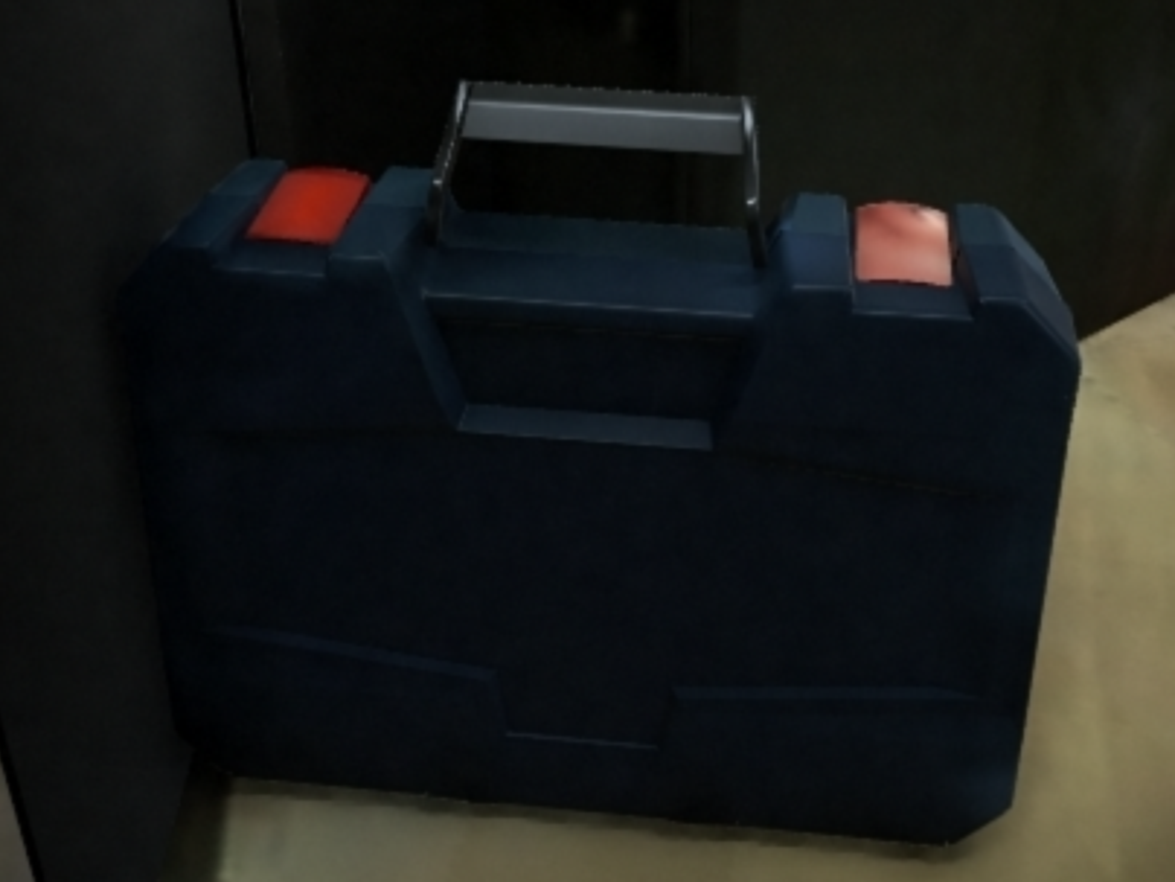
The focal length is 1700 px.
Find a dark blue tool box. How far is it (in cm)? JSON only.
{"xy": [865, 537], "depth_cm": 67.5}
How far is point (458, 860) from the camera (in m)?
0.75
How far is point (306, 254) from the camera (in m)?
0.66
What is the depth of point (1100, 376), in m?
1.06
